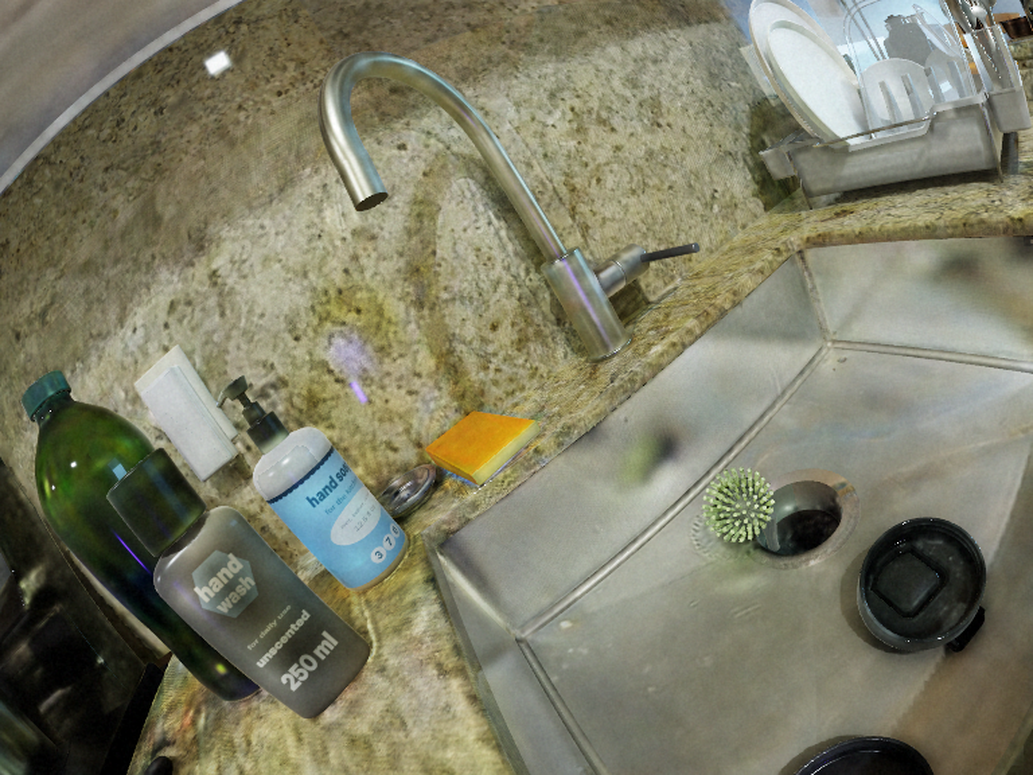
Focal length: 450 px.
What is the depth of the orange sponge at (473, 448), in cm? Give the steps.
True size ≈ 7.6 cm
Endpoints: (448, 470), (510, 417)
Size in the image = sqrt((510 - 448)^2 + (470 - 417)^2) = 82 px
Depth = focal length * true size / size in the image = 450 * 7.6 / 82 = 41.7 cm
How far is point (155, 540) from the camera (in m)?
0.167
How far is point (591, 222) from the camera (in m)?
0.499
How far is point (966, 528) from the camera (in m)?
0.205
